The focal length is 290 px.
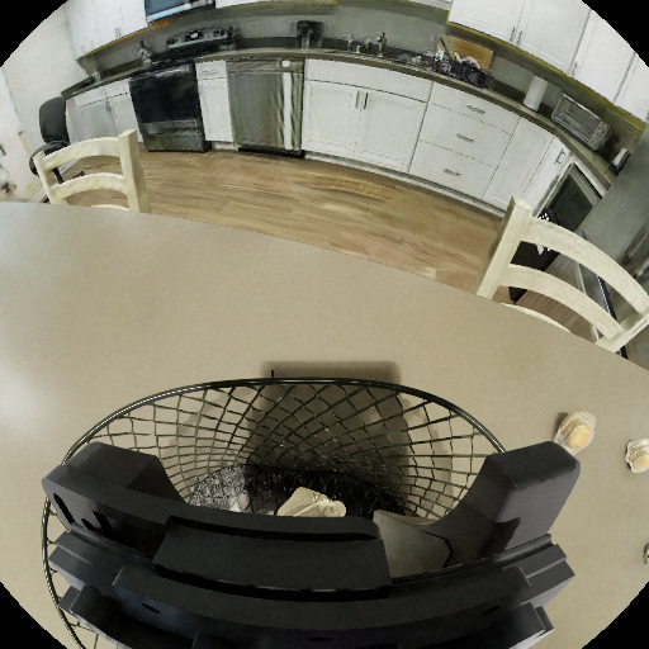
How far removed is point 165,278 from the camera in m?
0.249

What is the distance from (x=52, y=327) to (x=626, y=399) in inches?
27.34

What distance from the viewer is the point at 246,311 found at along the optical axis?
0.776 ft

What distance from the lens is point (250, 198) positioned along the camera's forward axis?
5.813 ft

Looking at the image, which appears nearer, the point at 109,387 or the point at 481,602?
the point at 481,602

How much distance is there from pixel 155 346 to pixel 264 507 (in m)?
0.155

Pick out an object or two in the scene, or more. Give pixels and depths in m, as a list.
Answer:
- cream wooden chair (491,278): 0.413 m
- black wire mesh basket (354,489): 0.167 m

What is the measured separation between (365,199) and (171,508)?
6.721ft

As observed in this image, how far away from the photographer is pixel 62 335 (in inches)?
8.09

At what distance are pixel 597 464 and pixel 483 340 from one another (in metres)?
0.200

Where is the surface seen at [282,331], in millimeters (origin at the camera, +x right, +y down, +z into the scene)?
(-34, 6, 229)

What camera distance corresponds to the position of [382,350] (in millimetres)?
227

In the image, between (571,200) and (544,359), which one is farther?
(571,200)

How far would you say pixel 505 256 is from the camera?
0.376 m

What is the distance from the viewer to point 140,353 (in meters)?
0.207

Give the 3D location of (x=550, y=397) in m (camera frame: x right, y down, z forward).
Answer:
(0.222, 0.072, 0.212)

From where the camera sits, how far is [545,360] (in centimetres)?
23.3

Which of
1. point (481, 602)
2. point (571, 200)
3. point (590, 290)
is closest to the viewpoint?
point (481, 602)
